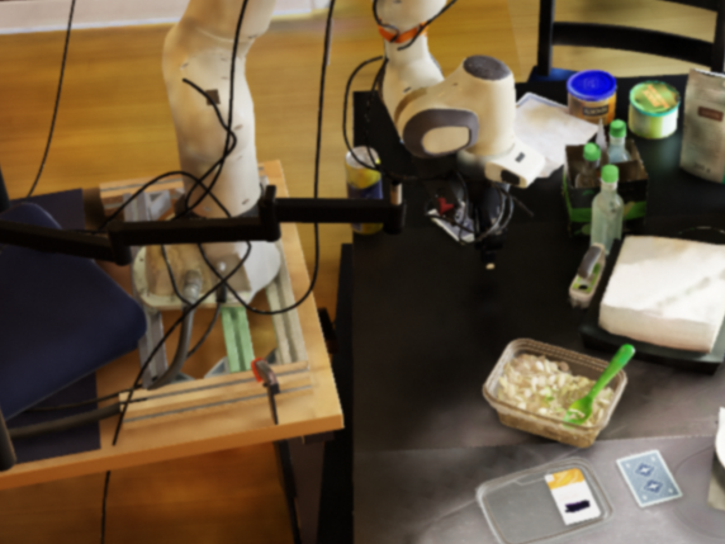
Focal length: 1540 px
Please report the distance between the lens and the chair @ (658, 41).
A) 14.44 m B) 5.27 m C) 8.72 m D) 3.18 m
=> D) 3.18 m
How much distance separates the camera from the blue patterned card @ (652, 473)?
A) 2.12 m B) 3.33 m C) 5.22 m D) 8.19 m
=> A) 2.12 m
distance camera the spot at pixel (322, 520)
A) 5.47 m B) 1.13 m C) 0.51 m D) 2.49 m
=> D) 2.49 m
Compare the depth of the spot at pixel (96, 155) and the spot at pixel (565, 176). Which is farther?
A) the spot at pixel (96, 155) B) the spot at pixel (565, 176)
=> A) the spot at pixel (96, 155)
